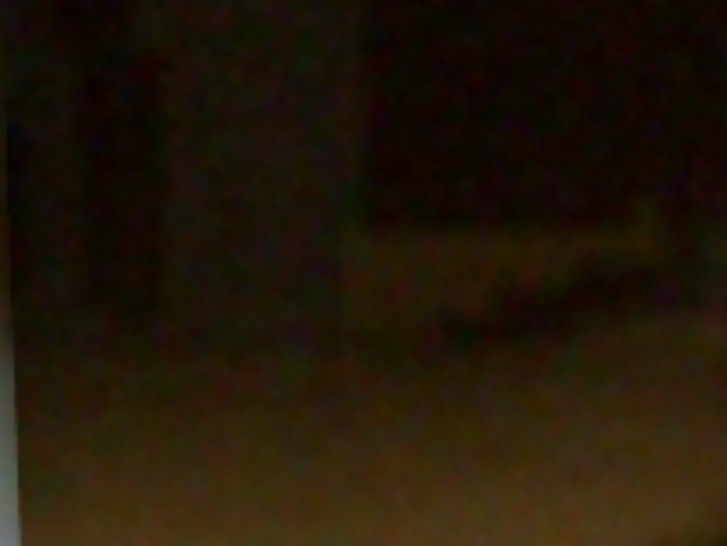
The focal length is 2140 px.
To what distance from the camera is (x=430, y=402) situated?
0.506ft

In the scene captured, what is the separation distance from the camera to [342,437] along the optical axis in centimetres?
15.5

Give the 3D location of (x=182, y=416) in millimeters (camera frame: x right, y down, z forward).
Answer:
(-13, 10, 152)

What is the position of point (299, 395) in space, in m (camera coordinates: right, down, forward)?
(-0.005, 0.009, 0.152)

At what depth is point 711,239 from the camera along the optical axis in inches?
5.90

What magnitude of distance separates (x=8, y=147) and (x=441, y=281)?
31mm

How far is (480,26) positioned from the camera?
13.9 cm

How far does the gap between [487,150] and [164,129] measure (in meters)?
0.022

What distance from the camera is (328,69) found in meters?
0.139

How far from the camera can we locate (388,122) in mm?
141

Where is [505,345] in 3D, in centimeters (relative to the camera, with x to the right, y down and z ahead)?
(1.0, 0.5, 15.2)

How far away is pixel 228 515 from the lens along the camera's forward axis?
15.7 cm

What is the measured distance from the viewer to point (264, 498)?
15.7 cm

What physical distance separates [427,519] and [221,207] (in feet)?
0.104

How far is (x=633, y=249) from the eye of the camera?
14.9cm
